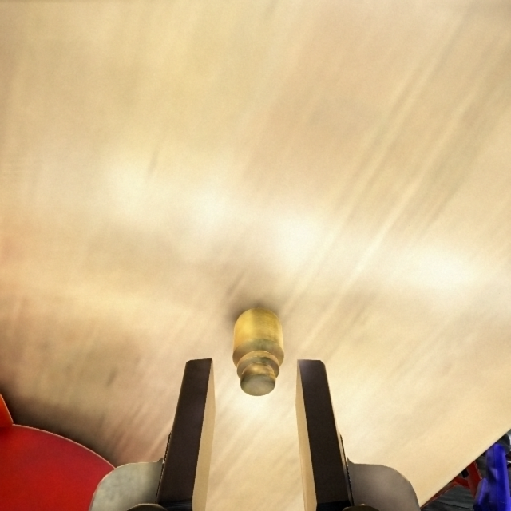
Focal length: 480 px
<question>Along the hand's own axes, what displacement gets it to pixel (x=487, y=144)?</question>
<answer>55 mm to the right, then 55 mm up, then 24 mm forward</answer>
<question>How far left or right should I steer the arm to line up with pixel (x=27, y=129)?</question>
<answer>52 mm to the left</answer>
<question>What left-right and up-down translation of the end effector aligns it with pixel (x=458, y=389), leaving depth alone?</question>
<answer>68 mm to the right, then 29 mm down</answer>
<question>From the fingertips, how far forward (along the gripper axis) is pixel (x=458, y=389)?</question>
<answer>roughly 26 mm</answer>
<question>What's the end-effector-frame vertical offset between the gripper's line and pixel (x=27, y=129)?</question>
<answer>59 mm up</answer>
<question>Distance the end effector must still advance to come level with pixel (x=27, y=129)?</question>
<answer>roughly 22 mm</answer>
